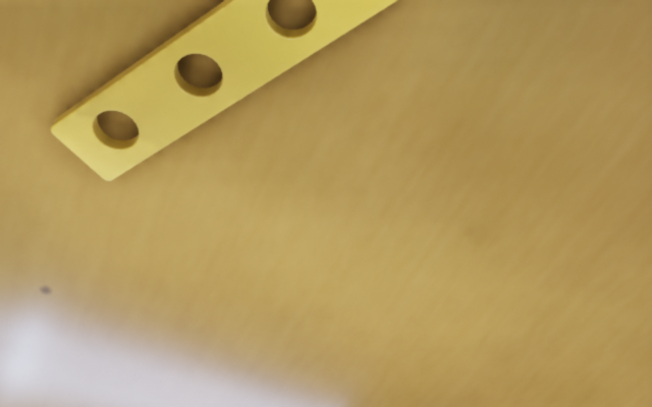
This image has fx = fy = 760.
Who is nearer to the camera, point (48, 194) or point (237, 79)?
Point (237, 79)
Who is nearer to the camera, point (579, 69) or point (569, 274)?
Point (579, 69)
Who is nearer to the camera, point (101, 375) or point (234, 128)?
Point (234, 128)
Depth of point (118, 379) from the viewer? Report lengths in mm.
Roughly 282 millimetres
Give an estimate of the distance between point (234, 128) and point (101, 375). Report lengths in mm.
Roughly 122 millimetres
